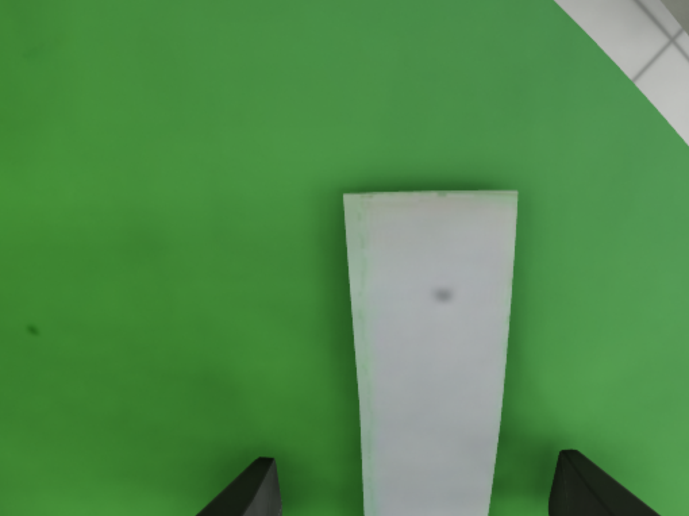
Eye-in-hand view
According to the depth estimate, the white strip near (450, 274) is 8.7cm from the camera.
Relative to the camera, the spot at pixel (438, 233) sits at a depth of 8.5cm.
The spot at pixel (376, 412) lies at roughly 9.7cm from the camera.
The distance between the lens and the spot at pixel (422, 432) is 9.8cm.
